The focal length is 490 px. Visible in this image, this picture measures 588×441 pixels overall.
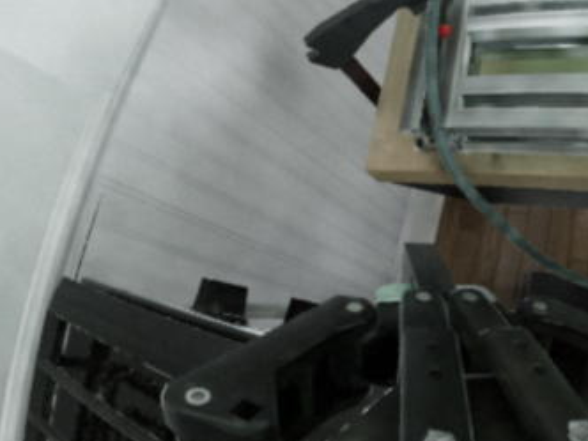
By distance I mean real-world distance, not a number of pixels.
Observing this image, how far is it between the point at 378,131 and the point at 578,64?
154 millimetres

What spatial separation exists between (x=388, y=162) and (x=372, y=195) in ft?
2.080

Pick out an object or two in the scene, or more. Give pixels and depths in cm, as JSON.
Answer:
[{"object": "stove grate", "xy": [174, 342], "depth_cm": 28.5}]

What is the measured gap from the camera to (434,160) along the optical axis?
320mm

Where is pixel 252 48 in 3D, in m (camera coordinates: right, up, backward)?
(-0.063, 0.246, -0.670)

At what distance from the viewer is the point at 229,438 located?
0.261 feet

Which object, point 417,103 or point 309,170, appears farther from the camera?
point 309,170

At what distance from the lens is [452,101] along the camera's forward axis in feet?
0.926

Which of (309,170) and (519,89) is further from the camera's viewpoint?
(309,170)

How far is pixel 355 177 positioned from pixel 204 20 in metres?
0.433

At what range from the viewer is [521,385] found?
0.080 meters

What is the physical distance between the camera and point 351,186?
2.971ft

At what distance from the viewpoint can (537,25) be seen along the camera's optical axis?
0.858 feet

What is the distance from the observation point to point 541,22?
0.260 m

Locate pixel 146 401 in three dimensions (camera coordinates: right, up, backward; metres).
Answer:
(-0.116, -0.138, -0.347)

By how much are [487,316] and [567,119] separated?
179 mm

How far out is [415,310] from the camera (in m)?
0.116
